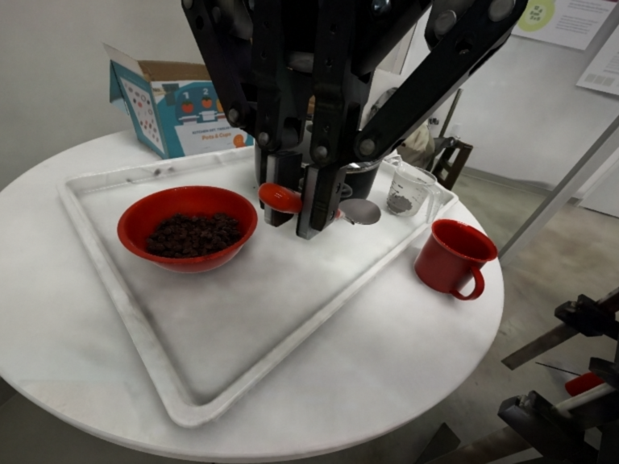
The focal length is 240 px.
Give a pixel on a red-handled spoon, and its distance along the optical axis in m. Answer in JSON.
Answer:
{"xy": [284, 198], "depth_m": 0.102}

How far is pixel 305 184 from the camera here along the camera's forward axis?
11.0 centimetres

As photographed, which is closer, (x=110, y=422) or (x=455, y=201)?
(x=110, y=422)

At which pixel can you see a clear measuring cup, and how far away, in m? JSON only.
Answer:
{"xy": [400, 199], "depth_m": 0.483}

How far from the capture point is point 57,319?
262mm

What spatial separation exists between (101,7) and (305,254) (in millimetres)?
878

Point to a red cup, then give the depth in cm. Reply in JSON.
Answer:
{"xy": [446, 257], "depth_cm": 33.1}

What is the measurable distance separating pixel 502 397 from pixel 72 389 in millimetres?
1380

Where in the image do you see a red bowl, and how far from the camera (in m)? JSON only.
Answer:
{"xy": [147, 209], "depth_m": 0.344}

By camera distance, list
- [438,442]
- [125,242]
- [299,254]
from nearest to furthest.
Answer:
[125,242], [299,254], [438,442]

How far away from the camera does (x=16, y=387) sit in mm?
215

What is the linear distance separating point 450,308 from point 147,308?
1.279 ft

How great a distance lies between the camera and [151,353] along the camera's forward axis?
0.220 metres

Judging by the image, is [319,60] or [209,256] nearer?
[319,60]

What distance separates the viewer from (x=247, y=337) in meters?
0.270

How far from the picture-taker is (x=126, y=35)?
0.741 meters

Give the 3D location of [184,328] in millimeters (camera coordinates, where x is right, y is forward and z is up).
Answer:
(-133, 268, -104)

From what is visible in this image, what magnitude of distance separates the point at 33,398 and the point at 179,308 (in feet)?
0.396

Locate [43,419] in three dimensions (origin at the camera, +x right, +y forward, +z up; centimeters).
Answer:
(-79.3, 76.2, -56.3)

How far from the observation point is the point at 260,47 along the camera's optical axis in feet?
0.302

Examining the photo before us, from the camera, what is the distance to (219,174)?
53.6cm
